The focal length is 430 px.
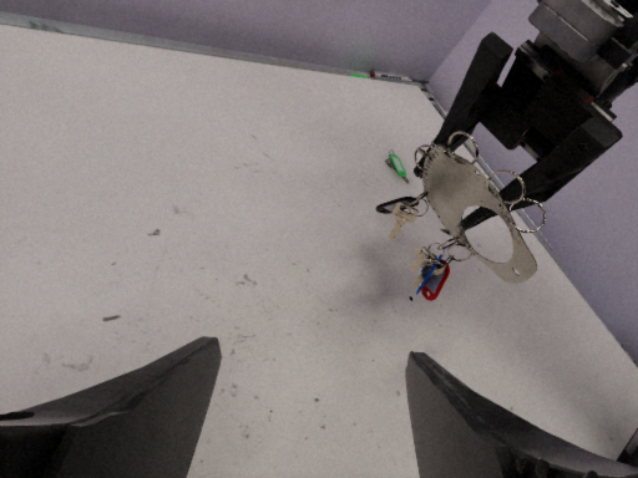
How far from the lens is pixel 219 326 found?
1.232ft

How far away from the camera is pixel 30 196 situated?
36.0 centimetres

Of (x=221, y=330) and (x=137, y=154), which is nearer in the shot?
(x=221, y=330)

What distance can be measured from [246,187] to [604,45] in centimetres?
35.4

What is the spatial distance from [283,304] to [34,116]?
0.30 m

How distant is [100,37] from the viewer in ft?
1.76

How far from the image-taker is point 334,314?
0.45m

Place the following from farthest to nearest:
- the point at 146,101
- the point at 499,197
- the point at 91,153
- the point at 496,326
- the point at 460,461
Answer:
the point at 496,326
the point at 146,101
the point at 91,153
the point at 499,197
the point at 460,461

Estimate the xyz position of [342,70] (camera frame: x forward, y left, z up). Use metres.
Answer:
(0.815, -0.044, 0.323)

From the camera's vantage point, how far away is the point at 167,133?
1.568ft

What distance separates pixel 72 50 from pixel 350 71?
50.1 centimetres

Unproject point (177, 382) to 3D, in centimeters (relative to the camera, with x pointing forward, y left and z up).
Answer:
(11.1, 3.7, -3.7)

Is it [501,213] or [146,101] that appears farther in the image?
[146,101]

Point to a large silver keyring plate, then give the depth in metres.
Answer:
(459,181), 0.305 metres

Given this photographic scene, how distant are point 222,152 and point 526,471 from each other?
0.48m

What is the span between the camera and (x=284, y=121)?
601 mm

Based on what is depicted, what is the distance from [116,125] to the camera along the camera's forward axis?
1.474 ft

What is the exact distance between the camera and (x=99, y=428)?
75mm
